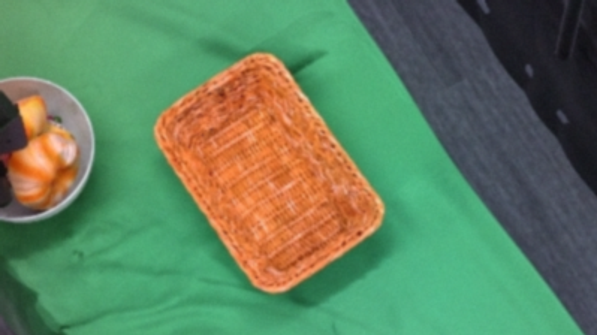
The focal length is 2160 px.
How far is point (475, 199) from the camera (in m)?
2.92
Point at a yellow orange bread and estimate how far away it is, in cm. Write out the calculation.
Location: (42, 184)
Edges: (20, 201), (65, 134)
Apparent span = √((65 − 20)² + (201 − 134)²) = 81 px
True span ≈ 10.7 cm
Depth = focal length × true span ÷ apparent span = 2160 × 10.7 ÷ 81 = 285.3 cm
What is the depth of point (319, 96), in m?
2.97
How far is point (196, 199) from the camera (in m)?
2.84
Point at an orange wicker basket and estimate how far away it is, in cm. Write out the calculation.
Location: (238, 183)
Edges: (205, 82), (330, 261)
Apparent span = √((330 − 205)² + (261 − 82)²) = 218 px
True span ≈ 29.8 cm
Depth = focal length × true span ÷ apparent span = 2160 × 29.8 ÷ 218 = 295.3 cm
